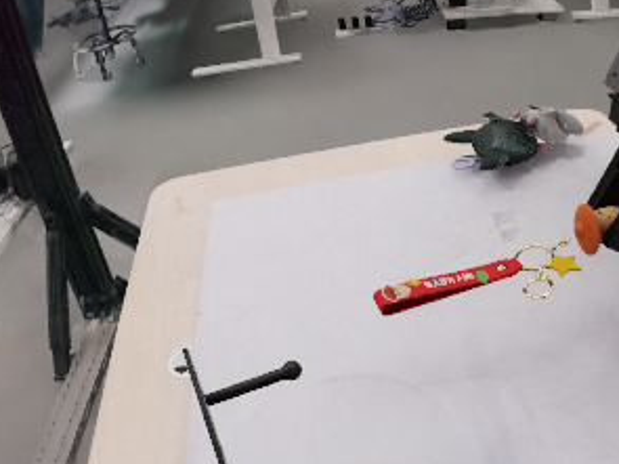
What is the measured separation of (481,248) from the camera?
0.608m

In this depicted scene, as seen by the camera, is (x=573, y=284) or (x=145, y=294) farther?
(x=145, y=294)

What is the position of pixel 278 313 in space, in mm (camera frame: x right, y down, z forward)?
(-27, 70, 580)

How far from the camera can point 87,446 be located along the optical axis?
129.8 centimetres

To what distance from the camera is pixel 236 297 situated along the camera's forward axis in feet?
1.996

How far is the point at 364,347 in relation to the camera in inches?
20.80

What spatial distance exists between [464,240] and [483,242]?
18mm

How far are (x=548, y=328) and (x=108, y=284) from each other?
1330 millimetres

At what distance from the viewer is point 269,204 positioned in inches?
28.89

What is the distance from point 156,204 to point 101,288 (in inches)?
34.10

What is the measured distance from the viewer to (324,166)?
827mm

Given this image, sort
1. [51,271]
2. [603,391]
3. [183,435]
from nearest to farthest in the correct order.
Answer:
[603,391]
[183,435]
[51,271]

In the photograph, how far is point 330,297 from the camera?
58.7 cm

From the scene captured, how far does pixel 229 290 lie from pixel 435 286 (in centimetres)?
22.5

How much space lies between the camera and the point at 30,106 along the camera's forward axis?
52.65 inches

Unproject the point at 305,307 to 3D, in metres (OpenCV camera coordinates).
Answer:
(-0.003, 0.065, 0.581)

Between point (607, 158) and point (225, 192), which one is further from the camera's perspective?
point (225, 192)

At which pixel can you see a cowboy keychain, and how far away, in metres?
(475, 278), 0.463 metres
